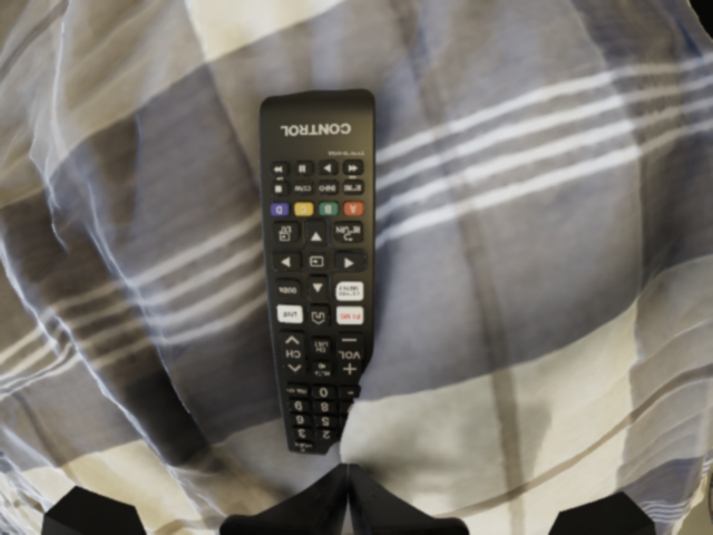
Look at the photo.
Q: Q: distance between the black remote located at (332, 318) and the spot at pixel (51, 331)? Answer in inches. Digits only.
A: 5.6
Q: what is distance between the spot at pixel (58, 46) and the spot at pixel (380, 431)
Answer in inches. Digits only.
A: 9.0
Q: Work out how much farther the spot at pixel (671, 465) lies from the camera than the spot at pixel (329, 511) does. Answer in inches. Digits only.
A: 2.4
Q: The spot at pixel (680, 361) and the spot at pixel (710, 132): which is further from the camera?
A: spot at pixel (680, 361)
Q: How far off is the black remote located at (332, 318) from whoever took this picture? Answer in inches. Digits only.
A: 5.4
